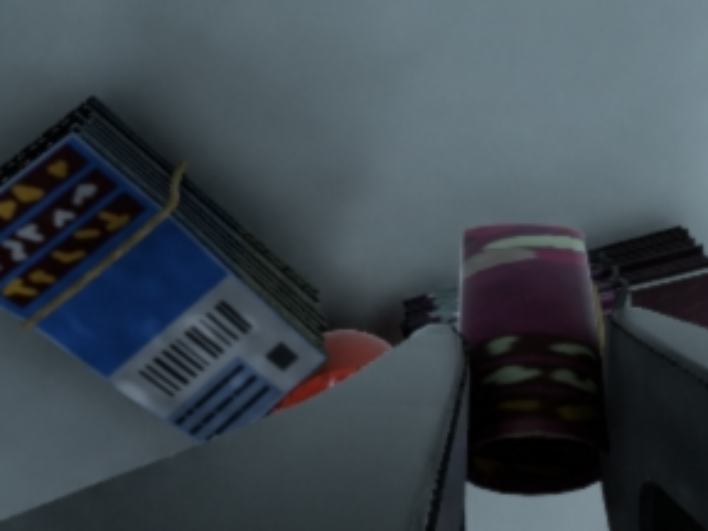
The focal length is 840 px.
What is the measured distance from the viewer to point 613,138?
0.136 metres

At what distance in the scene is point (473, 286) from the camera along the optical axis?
86 millimetres

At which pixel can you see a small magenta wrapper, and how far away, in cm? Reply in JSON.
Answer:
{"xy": [517, 421], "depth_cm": 7.1}

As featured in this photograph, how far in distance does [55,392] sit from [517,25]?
97mm

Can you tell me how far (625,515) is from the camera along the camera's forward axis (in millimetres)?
67

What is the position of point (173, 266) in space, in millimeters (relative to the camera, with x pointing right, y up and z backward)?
(-24, 0, -120)

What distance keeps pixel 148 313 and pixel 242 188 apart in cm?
2.5

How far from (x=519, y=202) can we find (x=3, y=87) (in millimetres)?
79

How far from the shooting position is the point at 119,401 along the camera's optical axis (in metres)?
0.150

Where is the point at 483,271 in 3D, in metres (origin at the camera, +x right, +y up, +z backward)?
(0.014, -0.001, -0.086)

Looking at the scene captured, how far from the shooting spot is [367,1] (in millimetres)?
123

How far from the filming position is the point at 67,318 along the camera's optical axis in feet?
0.403

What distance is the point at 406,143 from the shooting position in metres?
0.133

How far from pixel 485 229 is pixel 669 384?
1.74 inches

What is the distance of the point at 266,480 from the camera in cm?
3.2
